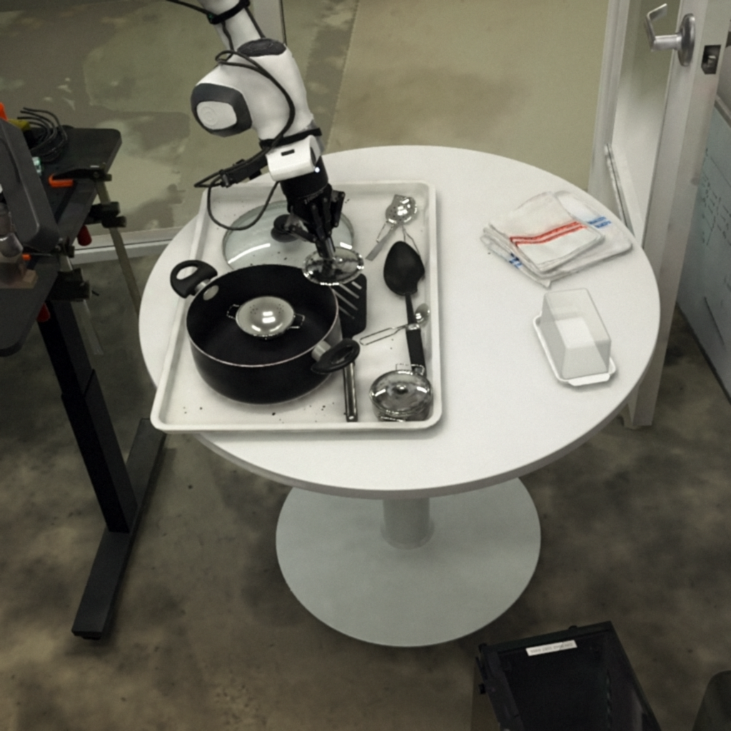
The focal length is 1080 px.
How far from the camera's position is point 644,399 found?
99.24 inches

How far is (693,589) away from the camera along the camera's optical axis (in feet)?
7.417

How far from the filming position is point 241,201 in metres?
2.111

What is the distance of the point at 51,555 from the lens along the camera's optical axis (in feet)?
7.893

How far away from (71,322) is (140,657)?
0.712m

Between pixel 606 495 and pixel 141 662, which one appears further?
pixel 606 495

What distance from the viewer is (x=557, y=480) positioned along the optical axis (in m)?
2.490

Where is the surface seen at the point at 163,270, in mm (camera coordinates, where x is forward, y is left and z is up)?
(1983, 370, 175)

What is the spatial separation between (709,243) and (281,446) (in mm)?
1462

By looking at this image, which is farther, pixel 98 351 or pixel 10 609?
pixel 10 609

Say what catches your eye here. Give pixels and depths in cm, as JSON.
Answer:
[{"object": "small lid", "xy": [348, 259], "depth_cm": 173.8}, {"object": "folded towel", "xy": [532, 223], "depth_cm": 194.8}, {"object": "black pot", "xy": [284, 379], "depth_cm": 165.7}, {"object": "butter dish cover", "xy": [562, 318], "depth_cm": 171.5}, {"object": "black handled utensil", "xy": [399, 281], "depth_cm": 191.3}]

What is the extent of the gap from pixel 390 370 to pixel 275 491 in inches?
33.01

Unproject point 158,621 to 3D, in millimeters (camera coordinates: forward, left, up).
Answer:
(2269, 435, -537)

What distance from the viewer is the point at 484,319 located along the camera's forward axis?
1839mm

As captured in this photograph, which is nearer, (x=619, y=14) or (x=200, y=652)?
(x=200, y=652)

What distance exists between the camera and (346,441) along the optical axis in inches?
65.29

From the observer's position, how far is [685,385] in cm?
268.5

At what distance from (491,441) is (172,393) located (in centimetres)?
51.8
